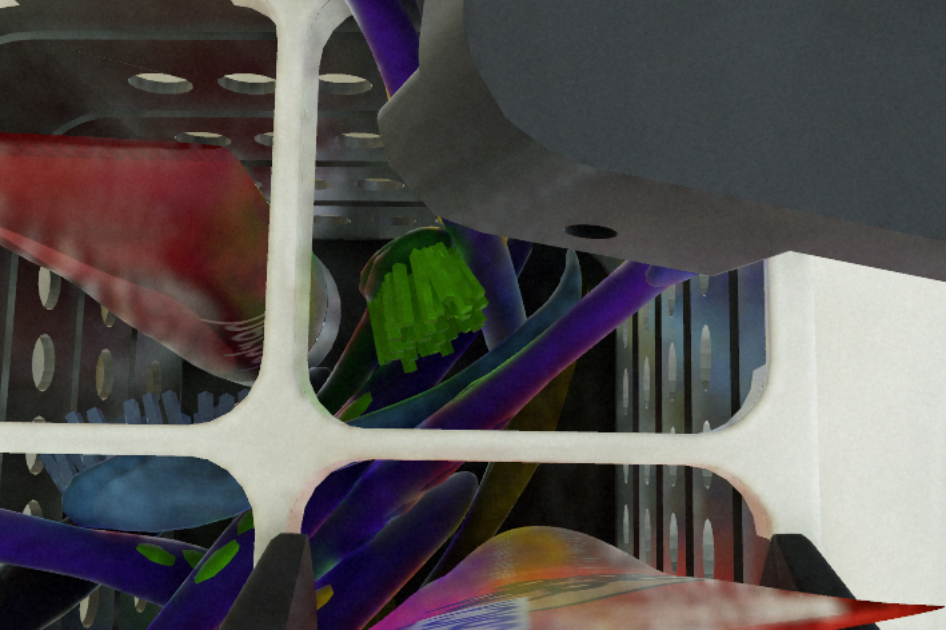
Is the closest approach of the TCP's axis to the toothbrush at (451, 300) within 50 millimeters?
yep
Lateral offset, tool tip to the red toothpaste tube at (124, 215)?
left by 48 millimeters
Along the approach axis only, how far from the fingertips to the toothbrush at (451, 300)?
60 millimeters
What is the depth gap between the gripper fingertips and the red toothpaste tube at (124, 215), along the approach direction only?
42 millimeters
